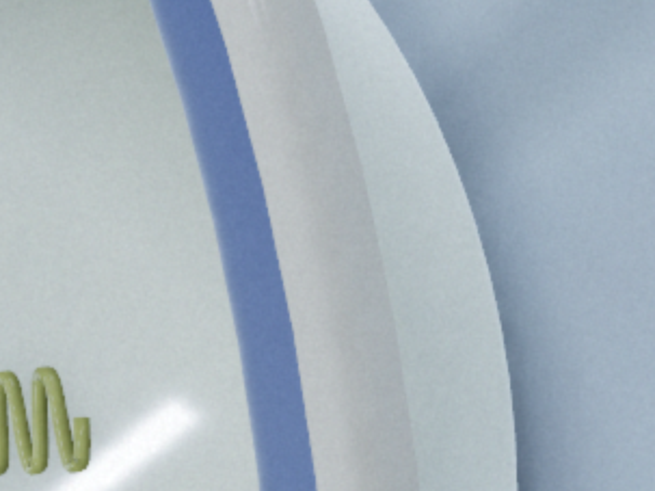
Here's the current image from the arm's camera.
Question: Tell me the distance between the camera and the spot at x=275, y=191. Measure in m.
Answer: 0.109

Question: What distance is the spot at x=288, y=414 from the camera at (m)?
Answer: 0.110

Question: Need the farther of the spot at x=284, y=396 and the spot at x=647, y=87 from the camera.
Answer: spot at x=647, y=87

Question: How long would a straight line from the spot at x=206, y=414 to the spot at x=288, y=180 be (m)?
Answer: 0.177

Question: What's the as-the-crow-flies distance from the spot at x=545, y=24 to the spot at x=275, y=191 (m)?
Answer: 0.142

